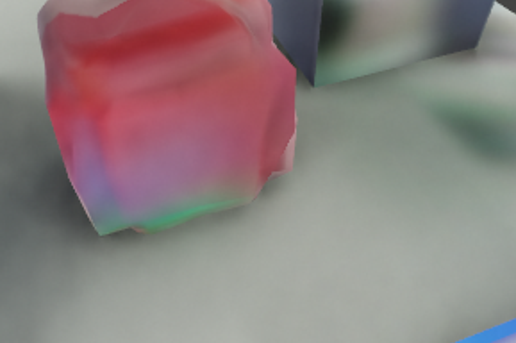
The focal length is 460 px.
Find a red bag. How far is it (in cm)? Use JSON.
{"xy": [140, 150], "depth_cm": 15.5}
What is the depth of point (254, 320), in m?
0.167
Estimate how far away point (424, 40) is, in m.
0.264
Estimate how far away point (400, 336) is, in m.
0.160
